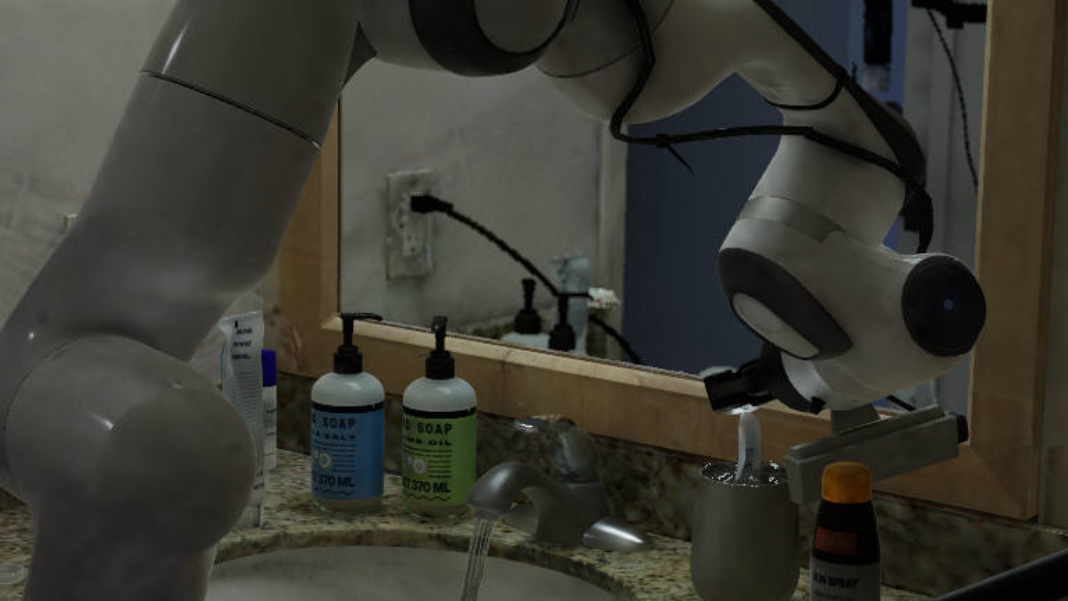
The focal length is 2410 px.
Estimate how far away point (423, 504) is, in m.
2.192
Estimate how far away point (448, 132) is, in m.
2.279
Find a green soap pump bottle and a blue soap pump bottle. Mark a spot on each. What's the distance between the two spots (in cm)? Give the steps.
Green soap pump bottle: at (449, 401), depth ≈ 217.5 cm
Blue soap pump bottle: at (340, 472), depth ≈ 220.0 cm
Gap across the image ≈ 12.1 cm
Depth gap = 220.0 - 217.5 = 2.5 cm
Total distance = √(gap across the image² + depth gap²) = √(12.1² + 2.5²) = 12.4 cm
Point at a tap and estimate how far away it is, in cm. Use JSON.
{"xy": [555, 507], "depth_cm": 211.3}
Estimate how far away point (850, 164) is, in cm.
165.3
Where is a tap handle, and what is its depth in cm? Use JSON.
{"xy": [569, 438], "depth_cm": 211.8}
